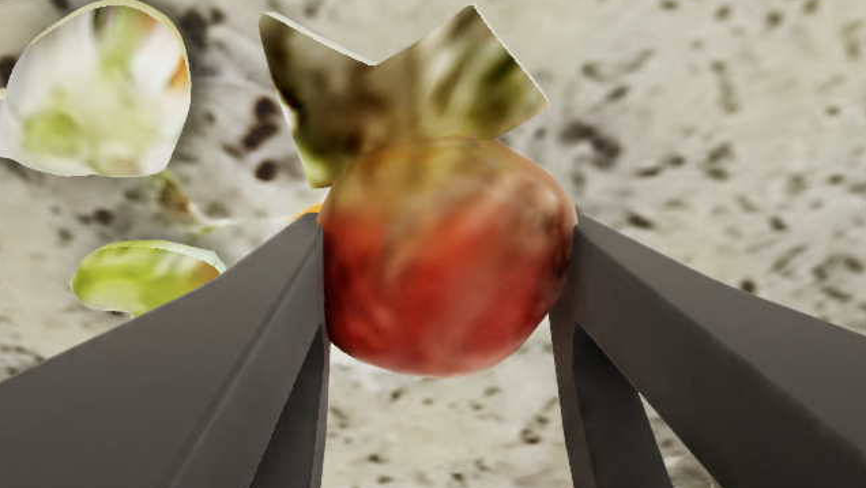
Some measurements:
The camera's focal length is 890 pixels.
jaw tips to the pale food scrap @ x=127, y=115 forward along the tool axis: 1.6 inches
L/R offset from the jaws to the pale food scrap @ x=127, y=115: Left 1.9 inches
